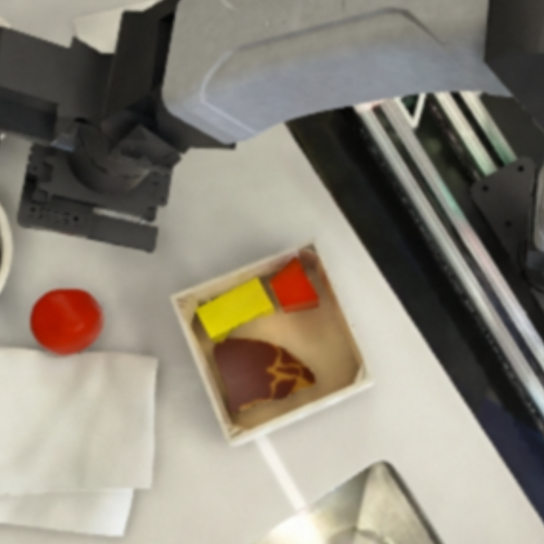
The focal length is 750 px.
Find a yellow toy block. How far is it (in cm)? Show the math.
Position in the image: (244, 309)
Opposite edges: (203, 326), (268, 294)
Size in the image = √((268 − 203)² + (326 − 294)²) = 72 px
True size ≈ 6.1 cm
Depth = focal length × true size / size in the image = 750 × 6.1 / 72 = 63.5 cm
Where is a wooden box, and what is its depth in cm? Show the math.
Position in the image: (339, 349)
Opposite edges: (243, 266), (303, 416)
Size in the image = √((303 − 243)² + (416 − 266)²) = 162 px
True size ≈ 13.4 cm
Depth = focal length × true size / size in the image = 750 × 13.4 / 162 = 62.0 cm
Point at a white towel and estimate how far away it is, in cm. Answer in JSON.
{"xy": [42, 409], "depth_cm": 63.7}
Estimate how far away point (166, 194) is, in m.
0.584
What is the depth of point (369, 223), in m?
0.746
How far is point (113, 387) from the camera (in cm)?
64.5
